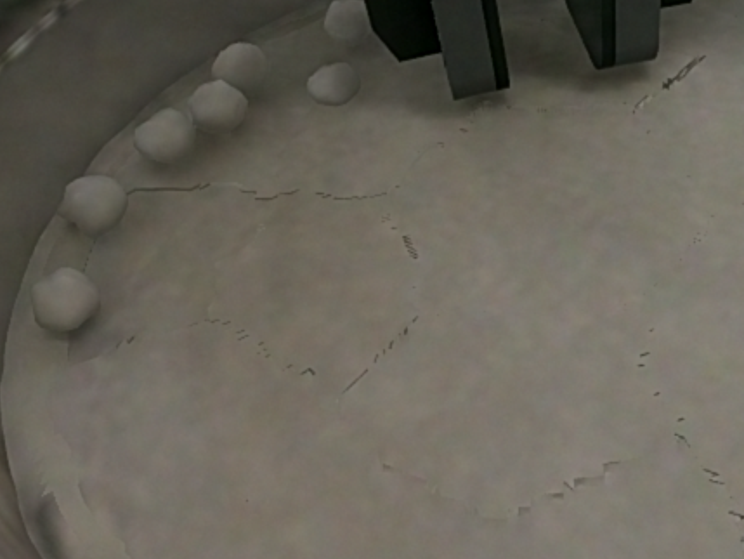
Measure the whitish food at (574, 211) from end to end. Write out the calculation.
Actual size ≈ 3.4 cm
Edges: (381, 214), (719, 209)
Apparent size = √((719 − 381)² + (214 − 209)²) = 338 px
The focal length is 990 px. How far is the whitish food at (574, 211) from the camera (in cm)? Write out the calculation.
Distance = focal length × actual size ÷ apparent size = 990 × 3.4 ÷ 338 = 10.0 cm
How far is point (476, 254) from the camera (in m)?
0.098
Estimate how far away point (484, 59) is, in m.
0.108
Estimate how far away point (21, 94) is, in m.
0.108
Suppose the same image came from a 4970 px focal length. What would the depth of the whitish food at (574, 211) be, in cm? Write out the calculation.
Distance = focal length × actual size ÷ apparent size = 4970 × 3.4 ÷ 338 = 50.0 cm
